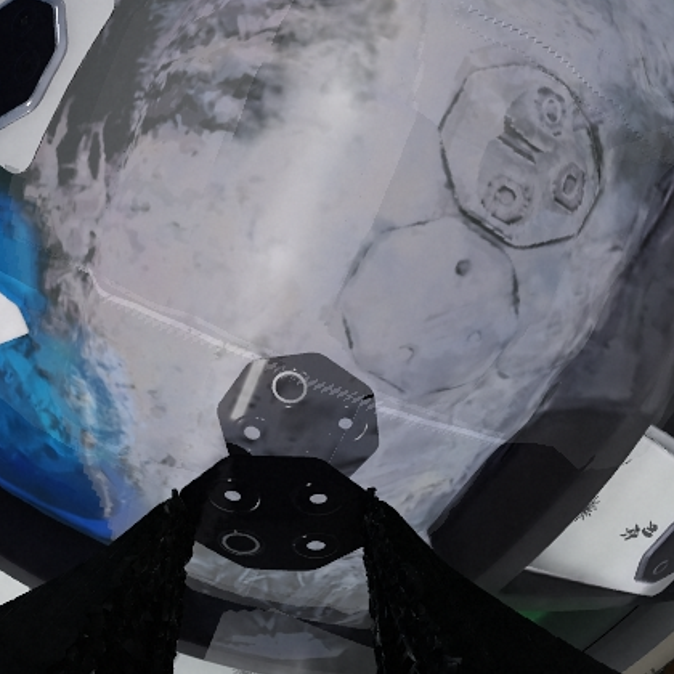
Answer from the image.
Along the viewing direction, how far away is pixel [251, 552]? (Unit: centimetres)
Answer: Pixel [251, 552] has a depth from the camera of 10.2 cm.
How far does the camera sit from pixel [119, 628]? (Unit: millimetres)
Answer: Pixel [119, 628] sits 47 mm from the camera.
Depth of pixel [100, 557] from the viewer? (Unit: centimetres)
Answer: The camera sees pixel [100, 557] at a depth of 5.6 cm.
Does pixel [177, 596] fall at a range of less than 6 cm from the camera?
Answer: Nope.
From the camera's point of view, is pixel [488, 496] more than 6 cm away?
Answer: Yep.
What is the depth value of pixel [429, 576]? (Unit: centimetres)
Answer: The distance between the lens and pixel [429, 576] is 5.9 cm.
